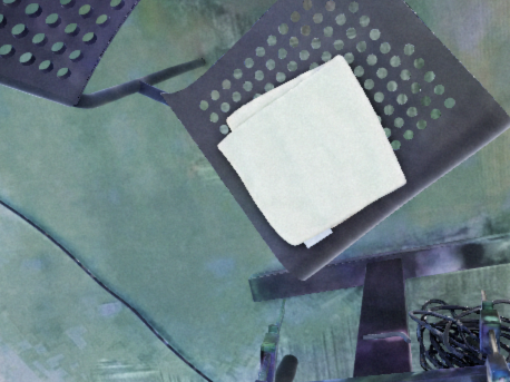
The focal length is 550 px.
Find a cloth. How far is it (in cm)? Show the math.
Position in the image: (336, 139)
Edges: (250, 193), (374, 111)
Size in pixels = sqrt((374 - 250)**2 + (193 - 111)**2) = 149 px
True size ~ 20.9 cm
Distance from the camera = focal length * true size / size in pixels = 550 * 20.9 / 149 = 77.1 cm
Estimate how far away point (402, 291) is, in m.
0.977
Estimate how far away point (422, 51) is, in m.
0.717
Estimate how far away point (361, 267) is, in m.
1.190
